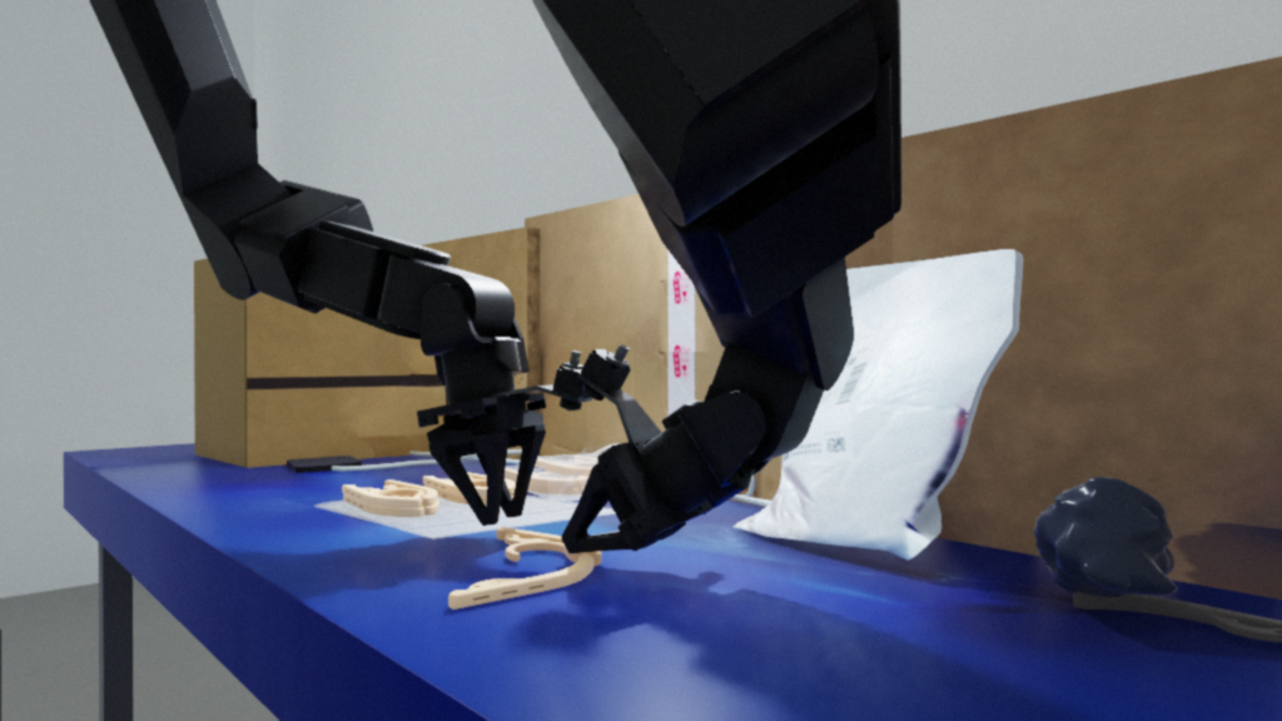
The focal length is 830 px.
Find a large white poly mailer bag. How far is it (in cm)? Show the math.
Position in the image: (907, 318)
Endpoints: (831, 544), (941, 258)
Size in the image = √((941 − 831)² + (544 − 258)²) = 306 px
Actual size ≈ 26.3 cm
Distance = focal length × actual size ÷ size in the image = 830 × 26.3 ÷ 306 = 71.3 cm
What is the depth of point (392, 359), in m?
1.26
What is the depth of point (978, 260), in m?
0.67
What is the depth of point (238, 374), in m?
1.16
